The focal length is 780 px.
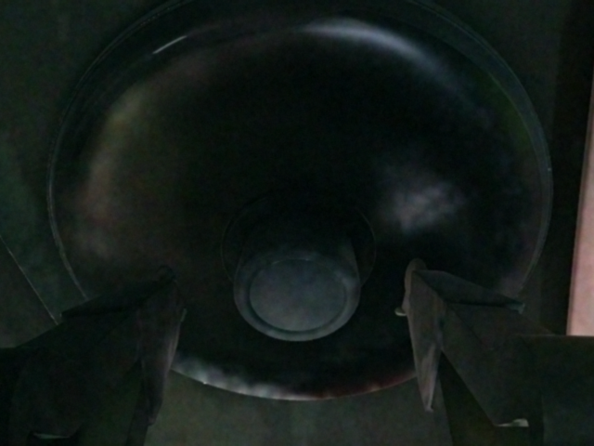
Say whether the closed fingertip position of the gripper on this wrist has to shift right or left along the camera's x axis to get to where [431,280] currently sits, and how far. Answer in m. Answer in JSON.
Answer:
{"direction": "right", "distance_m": 0.027}

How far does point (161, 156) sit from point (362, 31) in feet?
0.157

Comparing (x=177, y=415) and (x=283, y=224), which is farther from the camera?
(x=177, y=415)

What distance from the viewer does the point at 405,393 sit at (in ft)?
0.729

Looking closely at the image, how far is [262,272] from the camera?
0.157m

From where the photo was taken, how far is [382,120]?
15.3cm

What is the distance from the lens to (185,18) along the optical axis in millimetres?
146

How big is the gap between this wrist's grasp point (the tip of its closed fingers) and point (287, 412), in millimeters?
72

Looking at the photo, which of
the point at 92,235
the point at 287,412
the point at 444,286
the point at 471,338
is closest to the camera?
the point at 471,338

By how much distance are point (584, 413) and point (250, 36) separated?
0.295 ft

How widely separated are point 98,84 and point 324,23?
0.152ft

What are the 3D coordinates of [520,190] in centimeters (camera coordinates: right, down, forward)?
(4.8, -0.7, 16.6)

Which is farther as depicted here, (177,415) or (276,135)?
(177,415)

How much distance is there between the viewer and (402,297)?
7.13 inches

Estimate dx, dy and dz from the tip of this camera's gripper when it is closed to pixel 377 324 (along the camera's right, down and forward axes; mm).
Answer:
(20, 9, 19)

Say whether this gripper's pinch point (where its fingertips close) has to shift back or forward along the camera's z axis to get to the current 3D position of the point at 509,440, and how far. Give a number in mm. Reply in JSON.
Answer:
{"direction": "back", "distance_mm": 37}

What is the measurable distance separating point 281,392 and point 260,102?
0.282ft

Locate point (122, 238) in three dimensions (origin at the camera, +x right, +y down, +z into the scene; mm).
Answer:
(-38, 3, 172)

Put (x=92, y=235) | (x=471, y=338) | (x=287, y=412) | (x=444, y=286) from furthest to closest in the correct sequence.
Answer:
1. (x=287, y=412)
2. (x=92, y=235)
3. (x=444, y=286)
4. (x=471, y=338)

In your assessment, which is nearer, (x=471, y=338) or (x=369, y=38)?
(x=471, y=338)

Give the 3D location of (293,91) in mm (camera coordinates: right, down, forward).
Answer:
(-1, -25, 150)

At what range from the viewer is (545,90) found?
6.51 inches

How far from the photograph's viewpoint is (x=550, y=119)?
0.169 m

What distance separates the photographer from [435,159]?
15.9 cm

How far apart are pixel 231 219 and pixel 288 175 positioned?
0.054 feet

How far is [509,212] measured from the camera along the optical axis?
0.552 ft

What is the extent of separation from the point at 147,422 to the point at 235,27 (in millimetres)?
75
